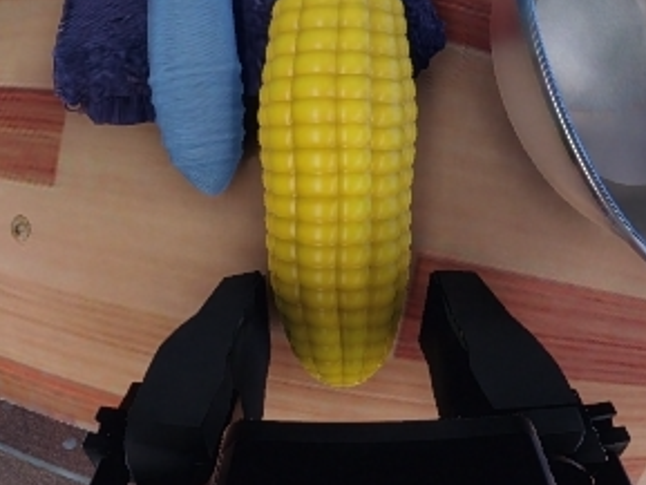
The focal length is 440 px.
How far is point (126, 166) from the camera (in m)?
0.111
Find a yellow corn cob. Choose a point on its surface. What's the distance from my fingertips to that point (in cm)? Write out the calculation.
Where the fingertips would meet: pixel (355, 319), depth ≈ 10.8 cm
Yellow corn cob: pixel (347, 10), depth ≈ 7.2 cm
Ahead = object depth - fingertip depth = 7.2 - 10.8 = -3.6 cm
Right of the fingertips ≈ -0.3 cm
Down from the fingertips ≈ -6.0 cm
Distance = √(ahead² + right² + down²) = √((-3.6)² + (-0.3)² + (-6.0)²) = 7.0 cm
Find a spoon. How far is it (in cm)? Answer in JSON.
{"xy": [197, 10], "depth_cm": 8.6}
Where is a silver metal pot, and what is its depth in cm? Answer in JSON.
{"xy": [593, 23], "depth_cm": 10.6}
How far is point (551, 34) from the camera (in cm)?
10.7
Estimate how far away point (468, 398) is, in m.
0.071
